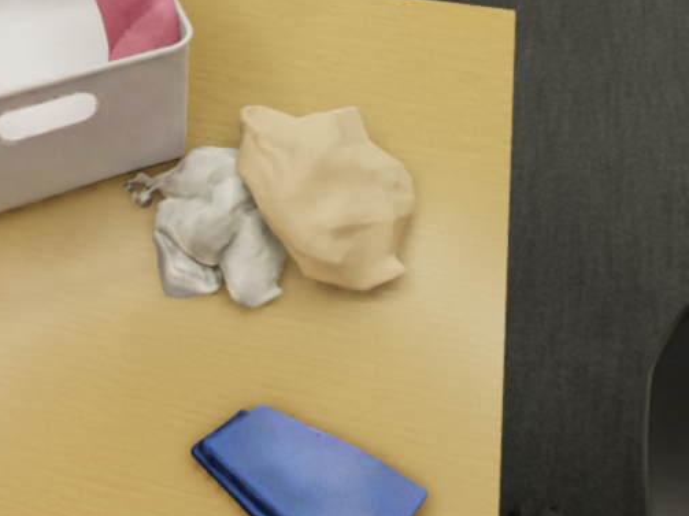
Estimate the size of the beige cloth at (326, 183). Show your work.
Physical size ≈ 21.0 cm
Edges: (274, 109), (394, 278)
Size in the image = √((394 - 274)² + (278 - 109)²) = 207 px
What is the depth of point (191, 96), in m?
0.83
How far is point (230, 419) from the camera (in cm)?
60.3
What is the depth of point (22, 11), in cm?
90.9
